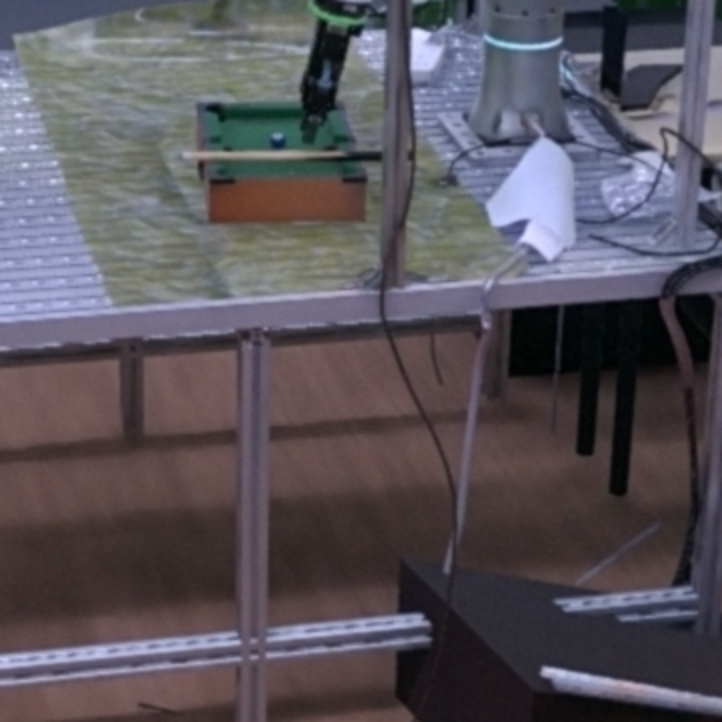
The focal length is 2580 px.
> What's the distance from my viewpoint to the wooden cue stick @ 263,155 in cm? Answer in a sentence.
That's 389cm.
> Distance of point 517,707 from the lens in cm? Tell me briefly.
Somewhere near 368cm.
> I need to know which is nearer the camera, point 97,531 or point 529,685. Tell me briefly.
Point 529,685, I think.
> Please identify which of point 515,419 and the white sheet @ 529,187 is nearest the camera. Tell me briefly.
The white sheet @ 529,187, it seems.
